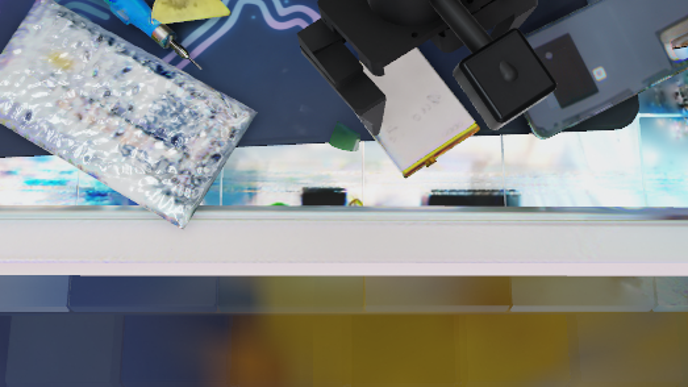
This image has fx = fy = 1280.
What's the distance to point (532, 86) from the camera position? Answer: The distance between the camera and point (532, 86) comes out to 70.0 cm.
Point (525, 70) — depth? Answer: Looking through the camera, point (525, 70) is about 70.1 cm away.
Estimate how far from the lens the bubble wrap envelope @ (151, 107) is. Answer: The distance between the lens and the bubble wrap envelope @ (151, 107) is 87.7 cm.
